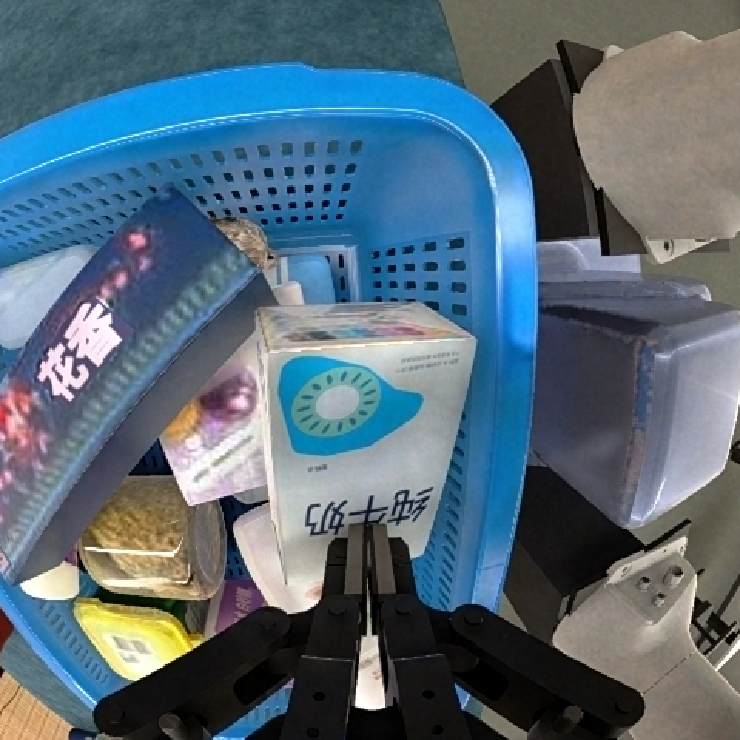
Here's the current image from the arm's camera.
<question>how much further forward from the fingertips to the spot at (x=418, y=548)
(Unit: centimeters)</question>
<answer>2.3 centimetres</answer>
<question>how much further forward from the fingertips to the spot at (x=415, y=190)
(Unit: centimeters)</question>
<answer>3.6 centimetres</answer>
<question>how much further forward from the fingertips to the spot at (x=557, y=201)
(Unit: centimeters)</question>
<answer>16.2 centimetres</answer>
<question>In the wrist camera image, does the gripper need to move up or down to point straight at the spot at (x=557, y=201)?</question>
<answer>up</answer>
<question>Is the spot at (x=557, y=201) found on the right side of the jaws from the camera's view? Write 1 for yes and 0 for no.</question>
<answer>1</answer>
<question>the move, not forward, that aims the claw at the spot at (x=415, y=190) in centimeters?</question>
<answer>right: 1.8 centimetres, up: 12.9 centimetres</answer>
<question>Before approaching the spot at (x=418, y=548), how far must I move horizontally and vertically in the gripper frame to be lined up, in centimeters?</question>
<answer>right: 2.3 centimetres, down: 1.9 centimetres</answer>
